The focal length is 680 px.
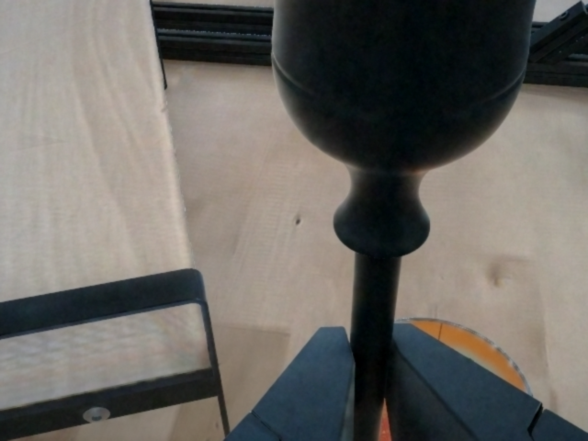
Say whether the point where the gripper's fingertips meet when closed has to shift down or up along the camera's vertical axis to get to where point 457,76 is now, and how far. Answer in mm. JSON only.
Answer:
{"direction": "up", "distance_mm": 34}

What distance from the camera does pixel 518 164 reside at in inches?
19.31

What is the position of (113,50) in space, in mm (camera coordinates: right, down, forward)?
(-86, -81, 326)

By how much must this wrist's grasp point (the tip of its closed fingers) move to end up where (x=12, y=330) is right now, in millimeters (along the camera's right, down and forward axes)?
(-77, 3, 52)

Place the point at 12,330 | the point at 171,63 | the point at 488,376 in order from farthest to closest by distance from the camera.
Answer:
the point at 171,63 > the point at 12,330 > the point at 488,376

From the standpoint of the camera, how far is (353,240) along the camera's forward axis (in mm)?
77

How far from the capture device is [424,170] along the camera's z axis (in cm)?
6.3

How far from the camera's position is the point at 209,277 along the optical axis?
0.418 m

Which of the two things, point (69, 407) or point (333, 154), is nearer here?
point (333, 154)

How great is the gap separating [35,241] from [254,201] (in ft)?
0.809

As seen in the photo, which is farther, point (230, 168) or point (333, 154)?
point (230, 168)

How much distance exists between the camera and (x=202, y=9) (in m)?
0.652

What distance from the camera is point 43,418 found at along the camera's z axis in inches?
7.28

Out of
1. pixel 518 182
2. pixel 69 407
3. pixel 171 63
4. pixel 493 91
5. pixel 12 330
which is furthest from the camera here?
pixel 171 63

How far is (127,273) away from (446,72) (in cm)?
18.0

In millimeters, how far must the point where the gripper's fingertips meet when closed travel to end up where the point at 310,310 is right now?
290

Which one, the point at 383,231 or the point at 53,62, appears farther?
the point at 53,62

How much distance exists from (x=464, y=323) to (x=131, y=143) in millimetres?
217

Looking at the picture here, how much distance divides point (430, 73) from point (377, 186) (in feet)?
0.063

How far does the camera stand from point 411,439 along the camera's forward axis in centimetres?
8.8

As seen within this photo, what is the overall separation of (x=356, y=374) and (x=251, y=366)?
0.280 meters

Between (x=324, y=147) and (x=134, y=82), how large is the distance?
0.852ft

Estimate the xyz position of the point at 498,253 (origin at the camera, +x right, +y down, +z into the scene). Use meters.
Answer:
(0.128, 0.020, 0.427)

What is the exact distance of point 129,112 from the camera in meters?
0.287

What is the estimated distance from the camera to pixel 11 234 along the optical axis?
234mm

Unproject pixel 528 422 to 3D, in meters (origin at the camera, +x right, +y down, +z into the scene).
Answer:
(0.024, 0.020, 0.069)

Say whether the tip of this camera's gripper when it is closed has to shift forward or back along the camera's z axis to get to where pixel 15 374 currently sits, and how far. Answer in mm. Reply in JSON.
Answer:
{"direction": "forward", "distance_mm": 83}
